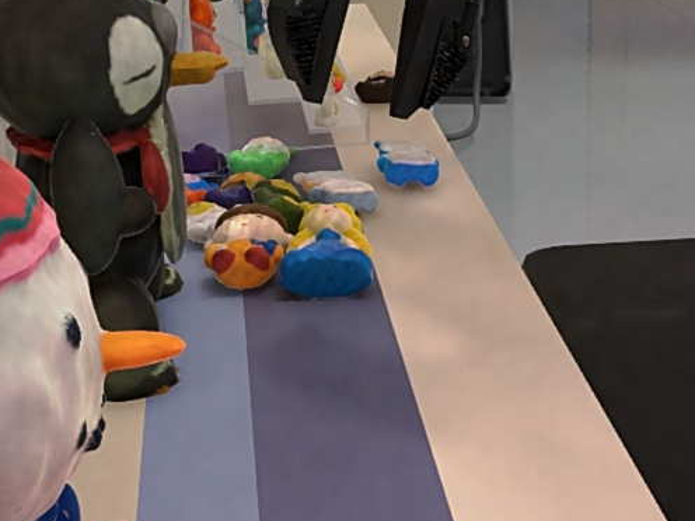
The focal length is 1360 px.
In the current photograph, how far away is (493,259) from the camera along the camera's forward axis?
77.8 centimetres

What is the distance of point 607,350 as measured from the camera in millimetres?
1062

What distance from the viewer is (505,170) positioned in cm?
226.9

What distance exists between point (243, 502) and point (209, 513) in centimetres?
1.5

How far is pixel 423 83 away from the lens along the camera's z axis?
84.3 cm

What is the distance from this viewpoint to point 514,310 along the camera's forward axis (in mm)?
712

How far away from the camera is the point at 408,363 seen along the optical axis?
2.171 feet

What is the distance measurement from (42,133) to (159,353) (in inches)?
10.28

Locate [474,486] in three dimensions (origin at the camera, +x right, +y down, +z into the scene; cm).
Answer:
(5.2, 9.2, 55.3)

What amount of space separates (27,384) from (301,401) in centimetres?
27.4

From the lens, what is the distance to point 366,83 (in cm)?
109.0

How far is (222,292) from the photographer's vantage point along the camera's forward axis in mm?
757

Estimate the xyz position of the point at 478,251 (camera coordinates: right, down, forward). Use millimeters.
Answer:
(76, -5, 791)

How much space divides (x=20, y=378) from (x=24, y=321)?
16mm
